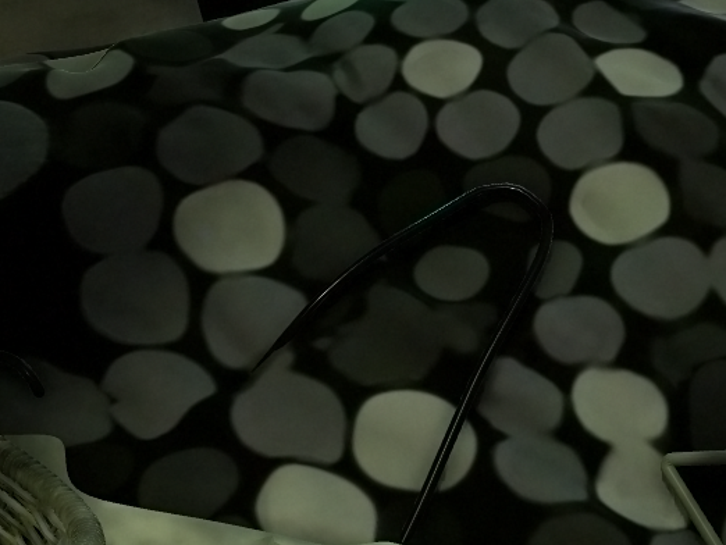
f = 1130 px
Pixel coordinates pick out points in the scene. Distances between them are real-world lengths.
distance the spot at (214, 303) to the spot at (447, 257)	4.5 in
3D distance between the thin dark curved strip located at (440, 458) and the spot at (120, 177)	8.6 in
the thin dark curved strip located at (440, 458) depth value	19.6 in
